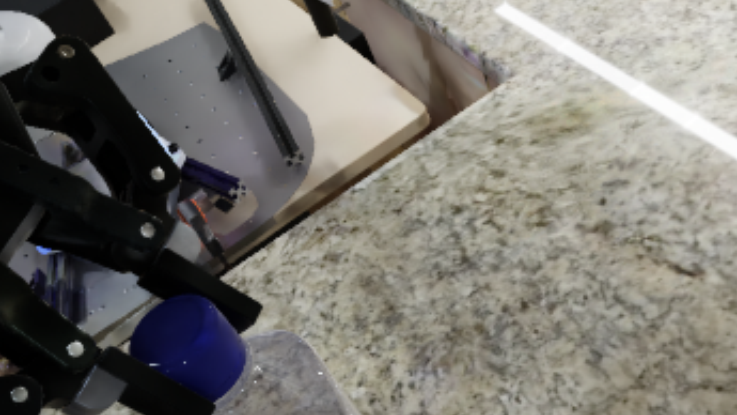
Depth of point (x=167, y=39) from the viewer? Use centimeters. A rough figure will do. around 131 centimetres
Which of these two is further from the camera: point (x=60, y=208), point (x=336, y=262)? point (x=336, y=262)
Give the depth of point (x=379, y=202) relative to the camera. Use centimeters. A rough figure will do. around 86 centimetres
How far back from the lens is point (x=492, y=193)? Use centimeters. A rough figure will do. around 82 centimetres
